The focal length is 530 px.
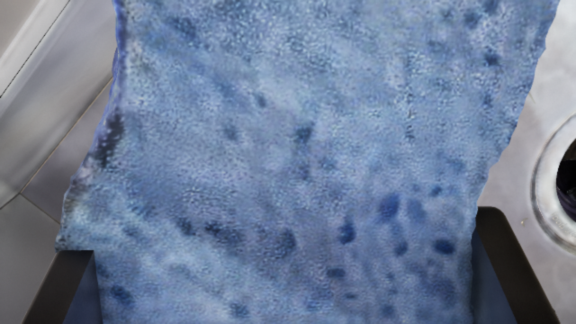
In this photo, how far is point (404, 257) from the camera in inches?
3.25

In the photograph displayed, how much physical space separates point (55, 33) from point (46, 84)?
1.71 inches

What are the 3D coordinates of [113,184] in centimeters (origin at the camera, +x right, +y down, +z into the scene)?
(-2.5, 0.3, 7.7)

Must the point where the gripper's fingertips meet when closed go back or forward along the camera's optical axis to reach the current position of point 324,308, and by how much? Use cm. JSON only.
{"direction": "back", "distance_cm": 1.7}

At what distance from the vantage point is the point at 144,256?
0.265 ft

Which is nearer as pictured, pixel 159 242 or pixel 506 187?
pixel 159 242

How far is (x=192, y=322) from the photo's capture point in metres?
0.084

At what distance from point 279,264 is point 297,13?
3.7 centimetres

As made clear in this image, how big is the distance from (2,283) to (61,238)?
26.4cm

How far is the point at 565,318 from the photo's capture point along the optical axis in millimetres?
376

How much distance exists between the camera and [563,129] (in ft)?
1.078

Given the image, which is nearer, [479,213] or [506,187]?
[479,213]

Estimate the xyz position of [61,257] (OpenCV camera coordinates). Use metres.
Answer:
(-0.034, 0.014, 0.079)

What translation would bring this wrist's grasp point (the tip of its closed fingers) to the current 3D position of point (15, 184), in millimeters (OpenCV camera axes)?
(-164, 1, 218)

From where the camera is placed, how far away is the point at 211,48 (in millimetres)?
69

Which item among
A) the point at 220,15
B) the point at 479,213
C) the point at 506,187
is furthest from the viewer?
the point at 506,187

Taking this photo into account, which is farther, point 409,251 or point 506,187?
point 506,187

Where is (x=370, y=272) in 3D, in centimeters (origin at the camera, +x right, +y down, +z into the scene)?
(1.3, 1.7, 8.3)

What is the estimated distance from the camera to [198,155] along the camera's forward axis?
76 mm

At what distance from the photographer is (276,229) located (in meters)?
0.080

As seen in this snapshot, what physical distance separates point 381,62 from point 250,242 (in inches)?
1.29

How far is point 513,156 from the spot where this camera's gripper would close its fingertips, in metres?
0.273

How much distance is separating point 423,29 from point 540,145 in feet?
0.970

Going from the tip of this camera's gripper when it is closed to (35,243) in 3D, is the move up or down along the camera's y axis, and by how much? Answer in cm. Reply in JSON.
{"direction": "down", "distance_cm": 3.9}

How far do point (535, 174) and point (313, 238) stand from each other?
0.995 ft

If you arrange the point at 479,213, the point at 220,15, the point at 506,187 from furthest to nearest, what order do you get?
the point at 506,187 → the point at 479,213 → the point at 220,15

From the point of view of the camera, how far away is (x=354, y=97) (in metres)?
0.073
